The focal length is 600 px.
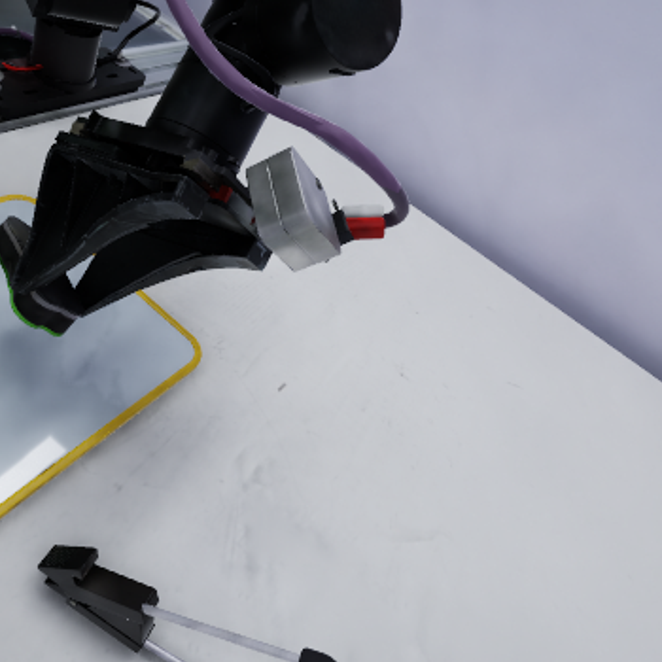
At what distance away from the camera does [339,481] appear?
0.438 m

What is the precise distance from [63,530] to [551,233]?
63.5cm

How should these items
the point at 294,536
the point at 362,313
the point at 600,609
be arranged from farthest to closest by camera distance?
the point at 362,313 > the point at 600,609 > the point at 294,536

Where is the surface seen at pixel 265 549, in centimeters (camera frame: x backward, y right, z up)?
(-38.0, -4.1, -13.2)

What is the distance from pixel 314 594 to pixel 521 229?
0.542 m

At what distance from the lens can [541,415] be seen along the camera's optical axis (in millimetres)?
595

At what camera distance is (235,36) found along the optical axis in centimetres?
30.1

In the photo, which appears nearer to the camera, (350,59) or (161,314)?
(350,59)

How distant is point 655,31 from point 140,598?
2.222ft

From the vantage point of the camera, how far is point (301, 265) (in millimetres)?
274

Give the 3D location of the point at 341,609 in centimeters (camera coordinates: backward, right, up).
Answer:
(-37.8, 0.5, -16.5)

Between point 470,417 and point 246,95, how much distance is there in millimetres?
396

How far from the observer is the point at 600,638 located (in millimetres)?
455

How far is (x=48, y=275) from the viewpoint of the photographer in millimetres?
302

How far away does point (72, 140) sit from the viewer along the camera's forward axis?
293 millimetres

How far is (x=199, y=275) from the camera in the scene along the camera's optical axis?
20.07 inches

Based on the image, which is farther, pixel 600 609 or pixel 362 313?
pixel 362 313
